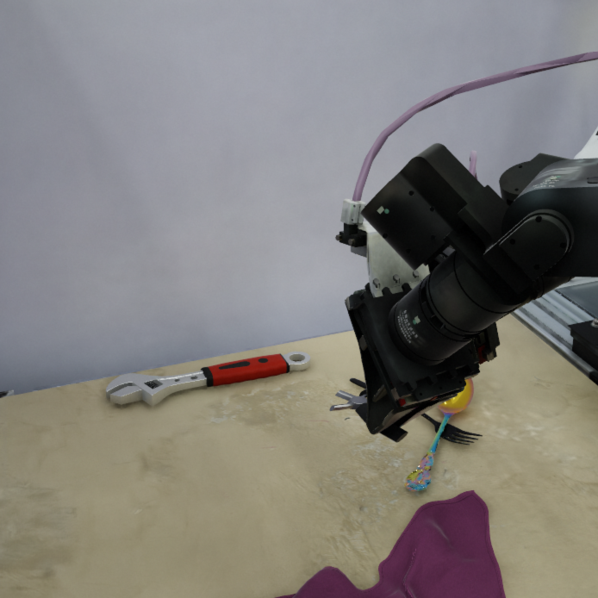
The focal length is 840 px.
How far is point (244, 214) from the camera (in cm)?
109.2
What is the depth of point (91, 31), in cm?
94.3
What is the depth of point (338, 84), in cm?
106.1
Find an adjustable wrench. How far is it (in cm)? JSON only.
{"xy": [148, 386], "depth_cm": 102.4}
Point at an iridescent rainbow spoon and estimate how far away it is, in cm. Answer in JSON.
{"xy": [414, 484], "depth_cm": 85.0}
